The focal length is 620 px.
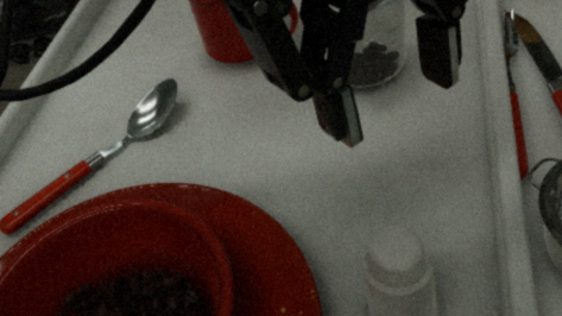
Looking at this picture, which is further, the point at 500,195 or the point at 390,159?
the point at 390,159

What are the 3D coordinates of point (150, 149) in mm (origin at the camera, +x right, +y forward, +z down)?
(-115, 539, -8)

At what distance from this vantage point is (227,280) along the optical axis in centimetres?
36.0

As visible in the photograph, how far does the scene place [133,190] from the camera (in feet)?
1.56

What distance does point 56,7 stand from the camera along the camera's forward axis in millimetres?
1958

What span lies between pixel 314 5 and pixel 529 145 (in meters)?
0.26

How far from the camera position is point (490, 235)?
1.375 feet

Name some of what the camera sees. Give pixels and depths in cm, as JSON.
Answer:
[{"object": "white shaker", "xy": [398, 256], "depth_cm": 33.6}]

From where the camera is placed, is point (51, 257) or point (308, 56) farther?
point (51, 257)

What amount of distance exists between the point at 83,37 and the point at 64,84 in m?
0.44

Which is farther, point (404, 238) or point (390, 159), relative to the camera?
point (390, 159)

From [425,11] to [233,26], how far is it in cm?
28.1

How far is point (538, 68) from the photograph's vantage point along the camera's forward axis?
51.9 cm

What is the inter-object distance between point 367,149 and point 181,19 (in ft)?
0.97

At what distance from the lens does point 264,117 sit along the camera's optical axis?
21.27 inches

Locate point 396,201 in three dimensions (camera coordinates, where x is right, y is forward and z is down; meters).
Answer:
(0.082, 0.452, 0.031)

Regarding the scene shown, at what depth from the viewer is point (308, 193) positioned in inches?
18.58

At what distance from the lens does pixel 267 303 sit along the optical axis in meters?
0.40
